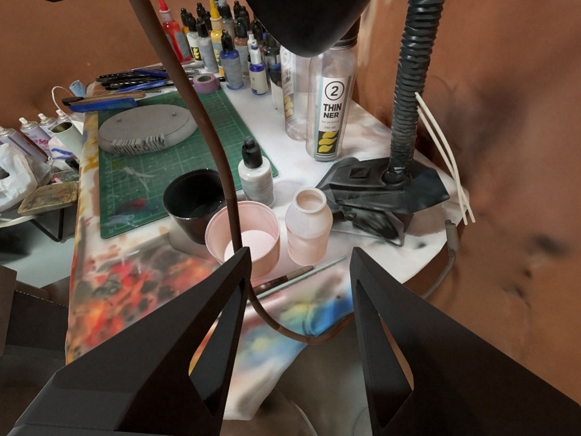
Q: What is the direct line distance between the clear bottle at (x=331, y=91) and the small plastic bottle at (x=316, y=221)? Use mm.
A: ~150 mm.
Q: For the small plastic bottle at (x=316, y=221) and the spot at pixel (x=151, y=180), which is farther from the camera?
A: The spot at pixel (x=151, y=180).
Q: Checking: how far is the black desk lamp at (x=388, y=185) from my camera right now? Use mm.
A: ~204 mm.
Q: How far is the spot at pixel (x=151, y=180) to the blue paint bottle at (x=228, y=68)? Use mm.
A: ~251 mm.
Q: Guess how far the blue paint bottle at (x=228, y=68) is from the lens. Use mm.
A: ~413 mm.
Q: Between the spot at pixel (x=26, y=295) and the clear bottle at (x=331, y=91), what's closest to the camera?
A: The clear bottle at (x=331, y=91).
Q: Is the spot at pixel (x=54, y=185) at a shallower depth than the spot at pixel (x=166, y=359)? Return a boolean.
A: False
